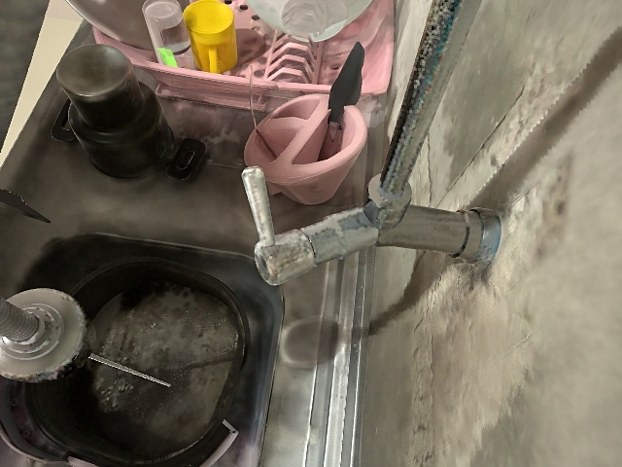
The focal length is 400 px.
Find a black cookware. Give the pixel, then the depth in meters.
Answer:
(108,124), 0.521 meters

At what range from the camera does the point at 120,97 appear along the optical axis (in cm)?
49.5

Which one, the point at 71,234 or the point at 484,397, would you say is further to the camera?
the point at 71,234

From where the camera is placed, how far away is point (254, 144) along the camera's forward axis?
534mm

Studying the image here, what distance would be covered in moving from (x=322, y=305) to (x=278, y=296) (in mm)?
64

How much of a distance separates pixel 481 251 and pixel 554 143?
2.62 inches

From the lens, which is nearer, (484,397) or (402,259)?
(484,397)

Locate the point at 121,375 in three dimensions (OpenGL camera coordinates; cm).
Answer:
(-25.7, -19.2, -54.8)

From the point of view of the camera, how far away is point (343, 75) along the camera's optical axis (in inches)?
19.52

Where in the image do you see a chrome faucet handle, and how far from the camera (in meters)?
[292, 258], 0.195 meters

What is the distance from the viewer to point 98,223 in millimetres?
567

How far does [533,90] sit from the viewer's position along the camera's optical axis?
0.22 m

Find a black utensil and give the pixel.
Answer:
(343, 85)

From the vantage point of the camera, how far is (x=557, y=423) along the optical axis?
16.0 centimetres

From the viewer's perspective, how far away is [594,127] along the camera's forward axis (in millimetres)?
166

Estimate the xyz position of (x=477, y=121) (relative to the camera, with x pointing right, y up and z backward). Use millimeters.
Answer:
(117, 79, -283)

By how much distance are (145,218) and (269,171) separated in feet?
0.70

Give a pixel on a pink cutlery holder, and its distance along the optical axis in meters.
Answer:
[301,123], 0.513 meters

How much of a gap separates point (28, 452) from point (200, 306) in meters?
0.25

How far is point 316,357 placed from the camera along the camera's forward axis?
51.0 cm

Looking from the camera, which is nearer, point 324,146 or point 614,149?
point 614,149

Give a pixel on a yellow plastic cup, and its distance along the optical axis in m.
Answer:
(220, 26), 0.612 m
